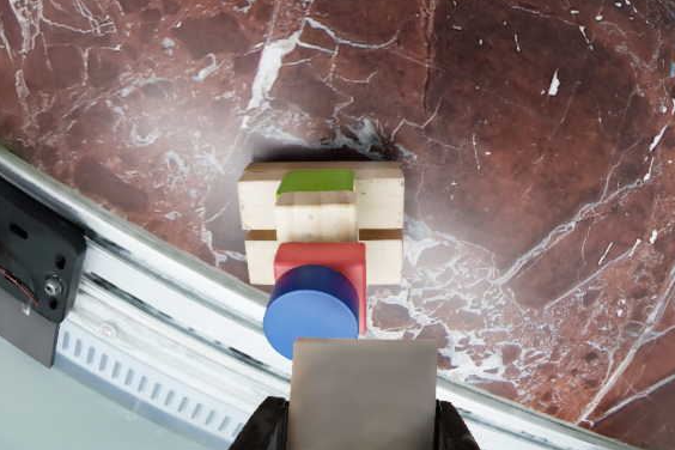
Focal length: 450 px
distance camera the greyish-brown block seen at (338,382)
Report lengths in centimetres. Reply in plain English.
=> The estimated depth of the greyish-brown block seen at (338,382) from the camera is 8.7 centimetres.
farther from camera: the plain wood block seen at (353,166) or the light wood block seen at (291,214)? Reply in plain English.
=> Looking at the plain wood block seen at (353,166) and the light wood block seen at (291,214), the one further back is the plain wood block.
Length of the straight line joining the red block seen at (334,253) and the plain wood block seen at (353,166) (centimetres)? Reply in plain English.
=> Taking depth into account, the red block seen at (334,253) and the plain wood block seen at (353,166) are 7.3 centimetres apart.
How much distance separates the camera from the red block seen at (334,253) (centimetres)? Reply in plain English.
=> The red block seen at (334,253) lies at roughly 15.1 centimetres from the camera.
